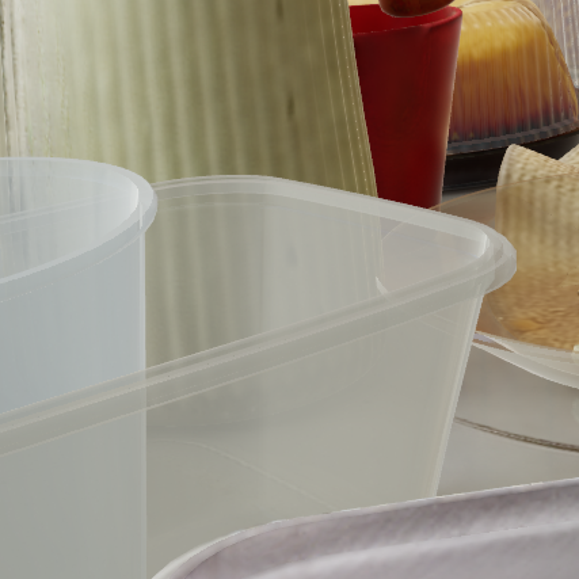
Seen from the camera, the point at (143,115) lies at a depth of 0.459m.
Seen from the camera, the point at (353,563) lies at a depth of 0.269m.
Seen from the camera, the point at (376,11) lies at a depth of 0.681m.
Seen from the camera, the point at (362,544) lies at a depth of 0.270m.
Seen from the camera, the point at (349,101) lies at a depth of 0.497m.
